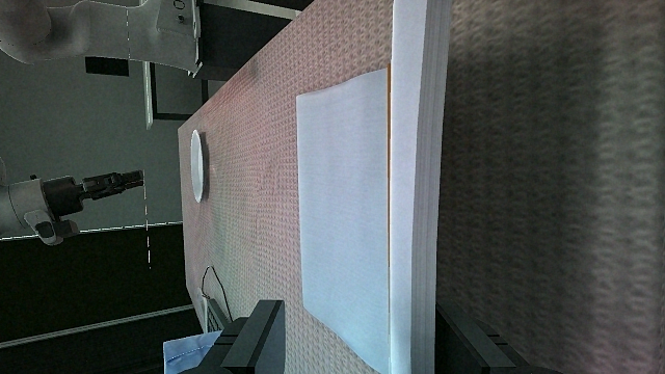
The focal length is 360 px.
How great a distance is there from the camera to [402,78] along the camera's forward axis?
10.4 centimetres

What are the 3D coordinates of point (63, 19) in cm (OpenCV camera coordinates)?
(-56.5, -35.3, 74.8)

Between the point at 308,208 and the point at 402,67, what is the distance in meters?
0.239

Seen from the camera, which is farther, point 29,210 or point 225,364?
point 29,210

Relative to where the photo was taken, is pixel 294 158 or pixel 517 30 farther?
pixel 294 158

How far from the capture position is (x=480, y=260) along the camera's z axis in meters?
0.176

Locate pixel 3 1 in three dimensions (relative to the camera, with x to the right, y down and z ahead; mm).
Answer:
(-559, -315, 604)

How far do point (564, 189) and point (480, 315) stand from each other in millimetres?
76

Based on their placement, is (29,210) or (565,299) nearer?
(565,299)

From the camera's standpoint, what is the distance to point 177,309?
5.374 feet

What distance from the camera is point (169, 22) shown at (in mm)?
780

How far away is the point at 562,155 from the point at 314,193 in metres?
0.213

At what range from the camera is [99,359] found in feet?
4.158

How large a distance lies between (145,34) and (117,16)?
0.059 m

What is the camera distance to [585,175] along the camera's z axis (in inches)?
5.25

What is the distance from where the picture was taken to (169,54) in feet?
2.652

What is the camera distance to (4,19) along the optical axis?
624 millimetres
